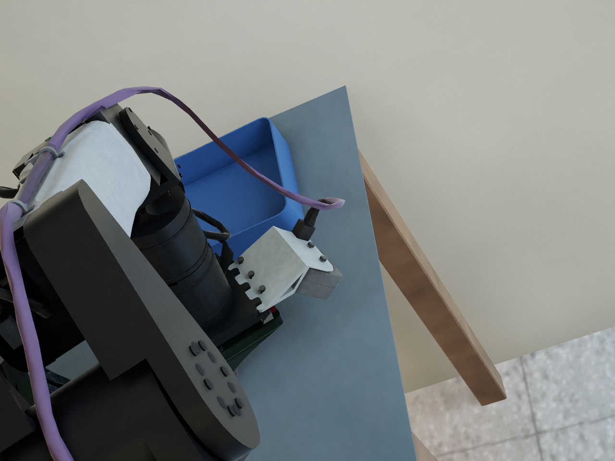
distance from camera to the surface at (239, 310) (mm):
653
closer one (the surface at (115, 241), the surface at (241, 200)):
surface at (115, 241)
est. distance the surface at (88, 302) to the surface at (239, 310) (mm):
329
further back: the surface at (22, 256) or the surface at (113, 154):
surface at (113, 154)
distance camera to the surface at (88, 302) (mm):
327
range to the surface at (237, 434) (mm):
334
